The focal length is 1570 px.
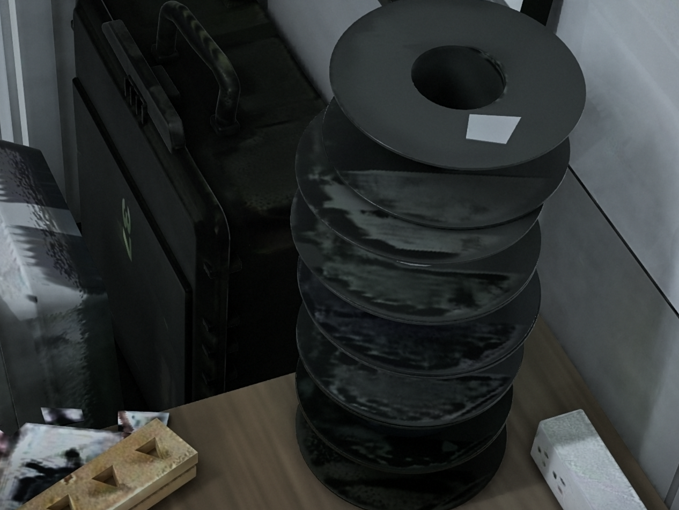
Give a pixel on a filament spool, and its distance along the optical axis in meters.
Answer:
[426,357], 1.282 meters

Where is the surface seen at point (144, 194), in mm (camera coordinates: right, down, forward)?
(-253, -79, 2038)

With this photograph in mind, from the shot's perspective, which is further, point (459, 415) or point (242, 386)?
point (242, 386)

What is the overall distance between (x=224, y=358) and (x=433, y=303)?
0.816 meters

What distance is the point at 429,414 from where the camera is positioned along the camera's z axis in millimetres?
1327

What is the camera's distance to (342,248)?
1.261 meters

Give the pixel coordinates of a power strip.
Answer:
[572, 459]

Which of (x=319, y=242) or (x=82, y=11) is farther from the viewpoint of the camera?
(x=82, y=11)

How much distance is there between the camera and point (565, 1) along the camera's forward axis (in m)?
1.396

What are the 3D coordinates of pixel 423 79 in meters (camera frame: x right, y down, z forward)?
(0.067, -0.140, 1.250)

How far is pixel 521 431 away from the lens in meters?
1.494

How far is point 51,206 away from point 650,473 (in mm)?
952

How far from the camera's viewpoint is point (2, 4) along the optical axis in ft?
7.083

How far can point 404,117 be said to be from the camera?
1.174 meters

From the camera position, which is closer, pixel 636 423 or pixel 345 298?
pixel 345 298

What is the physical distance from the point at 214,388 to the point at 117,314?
354 mm

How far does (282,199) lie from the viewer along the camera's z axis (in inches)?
74.61

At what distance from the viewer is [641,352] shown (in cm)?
143.0

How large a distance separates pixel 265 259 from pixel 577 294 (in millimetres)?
535
